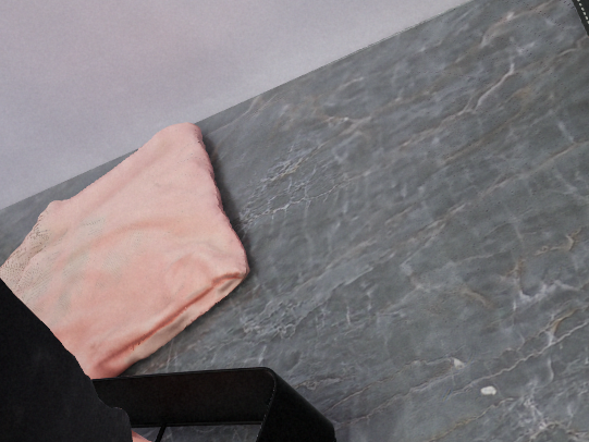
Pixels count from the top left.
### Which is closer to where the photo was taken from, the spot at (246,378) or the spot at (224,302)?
the spot at (246,378)

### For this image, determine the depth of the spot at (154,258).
24.7 inches

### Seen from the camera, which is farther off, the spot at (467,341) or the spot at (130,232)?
the spot at (130,232)

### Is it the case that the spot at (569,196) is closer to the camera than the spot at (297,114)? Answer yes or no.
yes

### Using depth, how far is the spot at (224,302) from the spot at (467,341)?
8.1 inches

